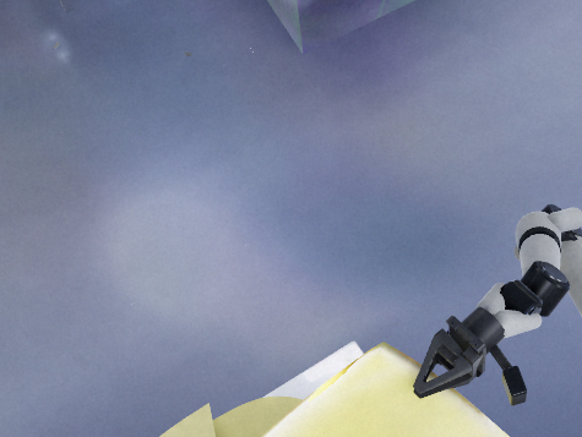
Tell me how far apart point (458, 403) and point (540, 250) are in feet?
0.993

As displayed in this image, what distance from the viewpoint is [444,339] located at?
2.242 meters

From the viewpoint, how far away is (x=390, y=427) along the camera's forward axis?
2228 mm

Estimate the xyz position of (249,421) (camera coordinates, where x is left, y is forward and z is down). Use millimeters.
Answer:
(73, 2960, 361)

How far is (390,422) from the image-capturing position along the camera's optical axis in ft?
7.327

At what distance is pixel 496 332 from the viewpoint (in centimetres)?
225.5

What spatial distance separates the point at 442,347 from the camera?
88.40 inches

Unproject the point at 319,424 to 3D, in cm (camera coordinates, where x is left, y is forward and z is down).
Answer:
(-3.8, 222.6, 27.6)

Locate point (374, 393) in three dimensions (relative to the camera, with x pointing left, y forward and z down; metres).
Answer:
(-0.113, 2.256, 0.239)

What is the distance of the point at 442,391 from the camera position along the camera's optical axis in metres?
2.261

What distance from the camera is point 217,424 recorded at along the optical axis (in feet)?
9.655

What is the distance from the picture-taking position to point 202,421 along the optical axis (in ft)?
9.517

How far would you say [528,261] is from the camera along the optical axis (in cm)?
240.7
